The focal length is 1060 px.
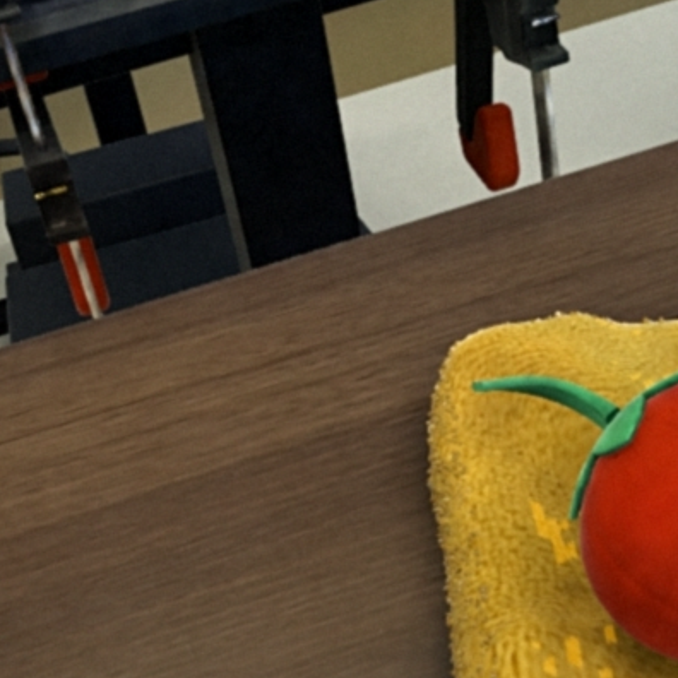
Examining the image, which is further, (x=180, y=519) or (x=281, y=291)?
(x=281, y=291)

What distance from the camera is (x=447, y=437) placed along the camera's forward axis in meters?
0.284

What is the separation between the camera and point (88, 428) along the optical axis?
13.11 inches

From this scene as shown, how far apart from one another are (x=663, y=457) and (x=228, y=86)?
459 millimetres

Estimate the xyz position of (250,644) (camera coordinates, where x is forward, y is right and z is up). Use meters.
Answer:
(0.253, -0.021, -0.072)

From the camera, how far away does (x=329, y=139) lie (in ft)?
2.104

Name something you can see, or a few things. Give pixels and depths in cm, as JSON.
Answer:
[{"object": "red tomato", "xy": [665, 493], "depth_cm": 18.9}]

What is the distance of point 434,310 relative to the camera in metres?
0.361

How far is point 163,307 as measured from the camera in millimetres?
389

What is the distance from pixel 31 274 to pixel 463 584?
1.224 meters

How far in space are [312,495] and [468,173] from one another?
70.48 inches

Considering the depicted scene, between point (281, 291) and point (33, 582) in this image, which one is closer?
point (33, 582)

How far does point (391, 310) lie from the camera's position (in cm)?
36.5

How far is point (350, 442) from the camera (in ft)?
1.016

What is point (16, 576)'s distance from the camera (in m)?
0.283

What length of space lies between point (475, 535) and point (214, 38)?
40.6cm

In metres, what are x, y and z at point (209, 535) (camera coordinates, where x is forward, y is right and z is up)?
(0.286, -0.035, -0.052)

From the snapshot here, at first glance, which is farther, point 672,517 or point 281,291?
point 281,291
